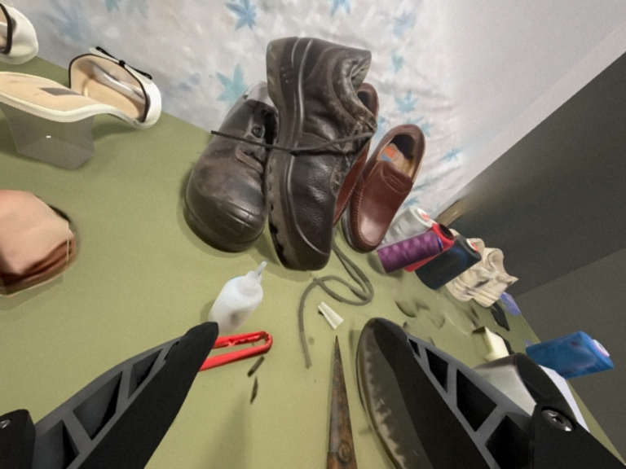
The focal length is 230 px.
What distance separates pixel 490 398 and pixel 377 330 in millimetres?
53

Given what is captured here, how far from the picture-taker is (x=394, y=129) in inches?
17.94

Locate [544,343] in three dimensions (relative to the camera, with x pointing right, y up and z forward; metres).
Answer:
(0.495, -0.233, 0.498)

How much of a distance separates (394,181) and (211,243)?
32.9 cm

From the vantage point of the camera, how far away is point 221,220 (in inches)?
9.17

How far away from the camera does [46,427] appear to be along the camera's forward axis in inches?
2.36

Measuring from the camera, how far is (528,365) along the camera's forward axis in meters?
0.300

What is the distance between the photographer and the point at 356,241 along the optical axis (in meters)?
0.401

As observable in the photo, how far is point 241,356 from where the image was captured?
207mm

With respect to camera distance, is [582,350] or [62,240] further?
[582,350]

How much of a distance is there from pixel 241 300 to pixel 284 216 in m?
0.106

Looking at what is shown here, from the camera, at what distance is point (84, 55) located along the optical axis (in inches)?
11.42

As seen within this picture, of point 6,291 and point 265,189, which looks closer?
point 6,291

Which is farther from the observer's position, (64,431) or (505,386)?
(505,386)

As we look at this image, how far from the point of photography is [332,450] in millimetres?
198

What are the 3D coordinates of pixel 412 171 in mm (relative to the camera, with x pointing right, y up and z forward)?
(206, 131, 482)

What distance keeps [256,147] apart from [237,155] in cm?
3.0
